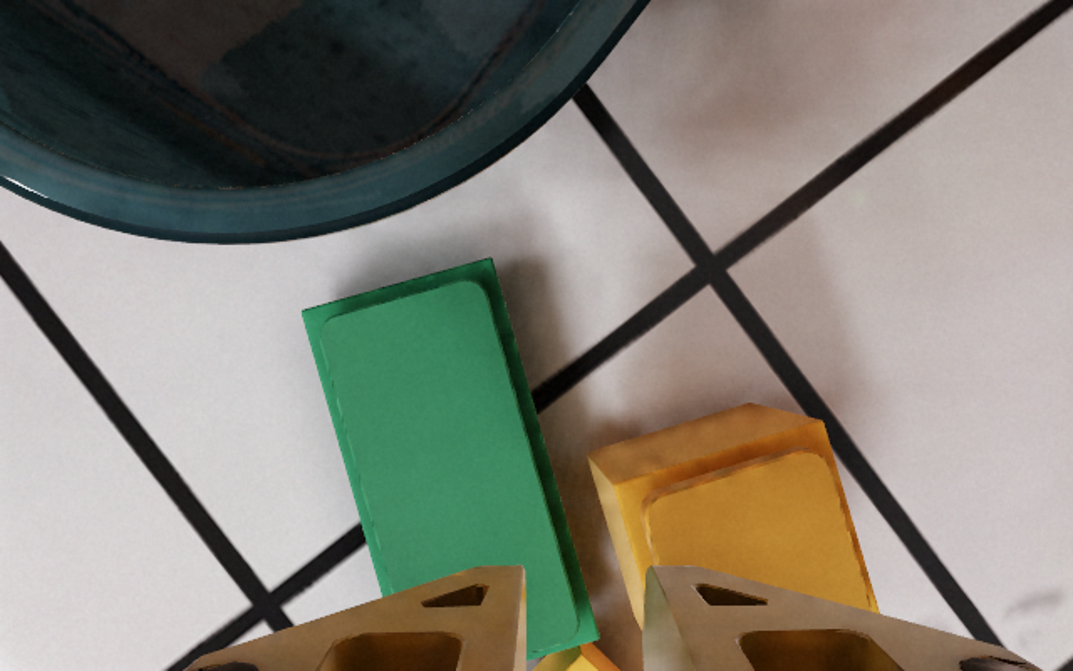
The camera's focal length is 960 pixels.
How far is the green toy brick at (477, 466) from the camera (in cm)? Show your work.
Actual size ≈ 3.1 cm
Endpoints: (355, 502), (546, 447)
Apparent size = √((546 - 355)² + (502 - 447)²) = 199 px
Depth = focal length × actual size / apparent size = 960 × 3.1 / 199 = 15.0 cm
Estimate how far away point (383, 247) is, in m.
0.172
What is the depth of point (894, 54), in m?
0.177
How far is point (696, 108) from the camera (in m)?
0.175
